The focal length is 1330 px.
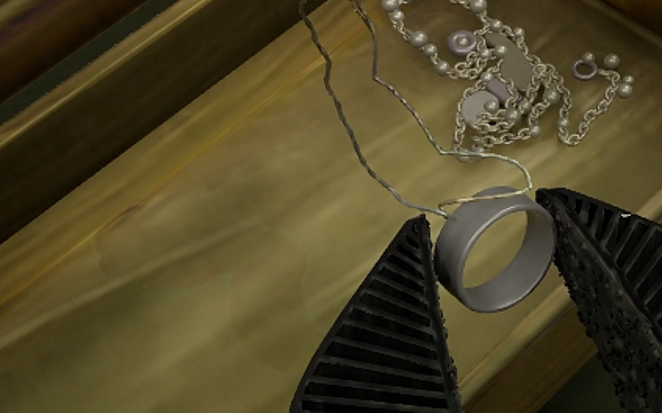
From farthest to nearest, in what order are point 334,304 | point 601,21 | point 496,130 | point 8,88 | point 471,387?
1. point 601,21
2. point 496,130
3. point 334,304
4. point 471,387
5. point 8,88

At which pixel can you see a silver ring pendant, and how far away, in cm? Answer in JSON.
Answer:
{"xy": [545, 237], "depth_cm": 23.9}

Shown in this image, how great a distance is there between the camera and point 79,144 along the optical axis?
0.384m

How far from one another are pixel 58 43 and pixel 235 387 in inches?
5.49

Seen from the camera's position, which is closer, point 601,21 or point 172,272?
point 172,272

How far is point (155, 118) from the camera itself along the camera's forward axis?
0.404 metres

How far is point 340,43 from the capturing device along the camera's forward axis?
0.424 meters

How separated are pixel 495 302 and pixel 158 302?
0.152 metres

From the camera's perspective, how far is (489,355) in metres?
0.313

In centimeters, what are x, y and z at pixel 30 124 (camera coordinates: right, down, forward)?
(-8.2, -2.3, 36.4)

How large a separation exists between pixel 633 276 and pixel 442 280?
0.108ft

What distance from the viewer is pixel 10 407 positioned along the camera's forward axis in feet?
1.157

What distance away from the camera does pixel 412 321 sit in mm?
216

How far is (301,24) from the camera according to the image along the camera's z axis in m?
0.430

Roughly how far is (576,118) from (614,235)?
0.174m

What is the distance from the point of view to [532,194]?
384mm

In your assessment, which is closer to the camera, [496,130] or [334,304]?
[334,304]

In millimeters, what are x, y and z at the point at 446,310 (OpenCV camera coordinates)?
(31, 28, 362)
